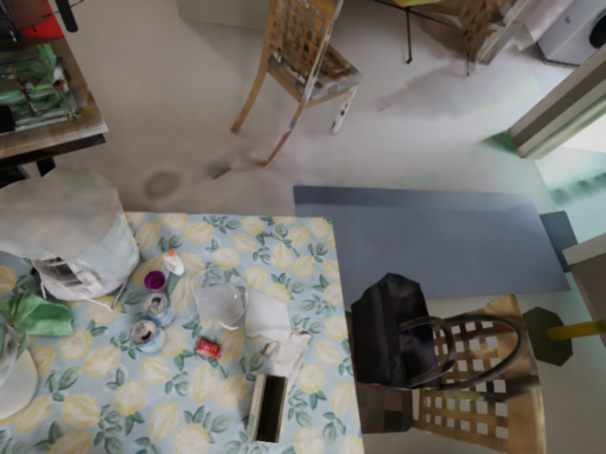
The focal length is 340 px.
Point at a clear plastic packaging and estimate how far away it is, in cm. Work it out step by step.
Pixel: (211, 309)
Opposite edges: (184, 295), (247, 300)
Size in pixels = sqrt((247 - 184)**2 + (300 - 295)**2) = 63 px
Real size ~ 17.2 cm
Depth = focal length * real size / size in pixels = 340 * 17.2 / 63 = 92.8 cm
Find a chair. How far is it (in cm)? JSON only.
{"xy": [309, 80], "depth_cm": 168.3}
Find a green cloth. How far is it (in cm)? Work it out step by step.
Pixel: (41, 318)
Opposite edges: (6, 297), (70, 334)
Size in pixels = sqrt((70 - 6)**2 + (334 - 297)**2) = 74 px
Real size ~ 18.0 cm
Depth = focal length * real size / size in pixels = 340 * 18.0 / 74 = 82.7 cm
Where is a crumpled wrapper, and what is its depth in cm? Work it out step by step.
Pixel: (282, 353)
Opposite edges: (262, 345), (302, 363)
Size in pixels = sqrt((302 - 262)**2 + (363 - 345)**2) = 44 px
Real size ~ 11.8 cm
Depth = focal length * real size / size in pixels = 340 * 11.8 / 44 = 91.2 cm
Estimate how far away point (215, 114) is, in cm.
218.2
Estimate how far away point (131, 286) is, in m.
0.927
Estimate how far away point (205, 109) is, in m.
2.182
